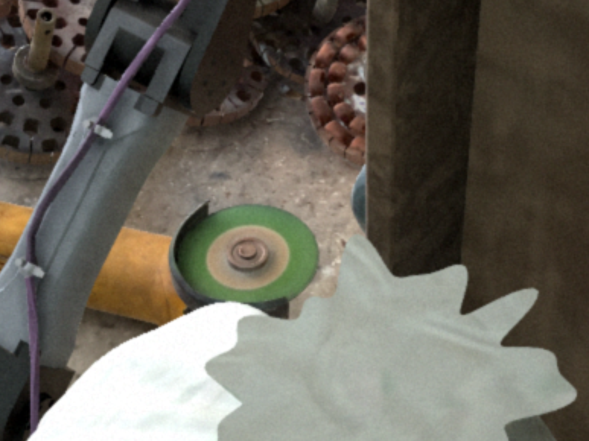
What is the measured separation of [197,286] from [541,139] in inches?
17.25

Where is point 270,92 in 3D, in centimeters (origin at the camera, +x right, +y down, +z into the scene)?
(-2.1, -10.9, 190.5)

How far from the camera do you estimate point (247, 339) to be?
0.934 metres

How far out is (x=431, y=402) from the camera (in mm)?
912

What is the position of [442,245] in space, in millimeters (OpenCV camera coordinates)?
(94, 16, 1430)

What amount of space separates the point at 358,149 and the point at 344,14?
6.01 inches

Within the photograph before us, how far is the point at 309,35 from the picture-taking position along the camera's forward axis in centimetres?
190.5

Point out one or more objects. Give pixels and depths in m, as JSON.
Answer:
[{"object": "black bare stator", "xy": [28, 84], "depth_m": 1.831}]

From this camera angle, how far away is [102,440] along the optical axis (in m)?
1.054

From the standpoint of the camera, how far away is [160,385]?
1.094 metres

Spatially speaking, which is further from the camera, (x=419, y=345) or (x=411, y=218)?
(x=411, y=218)

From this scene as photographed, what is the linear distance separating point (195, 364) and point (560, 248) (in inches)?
12.81

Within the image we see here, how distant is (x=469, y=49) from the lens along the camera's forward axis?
1317 mm

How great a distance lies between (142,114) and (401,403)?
24.32 inches

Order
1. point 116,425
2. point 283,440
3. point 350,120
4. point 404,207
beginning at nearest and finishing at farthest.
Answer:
point 283,440 → point 116,425 → point 404,207 → point 350,120

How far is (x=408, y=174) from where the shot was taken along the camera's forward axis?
133.2 centimetres

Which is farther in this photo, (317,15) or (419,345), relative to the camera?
(317,15)

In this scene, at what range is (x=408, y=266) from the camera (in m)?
1.402
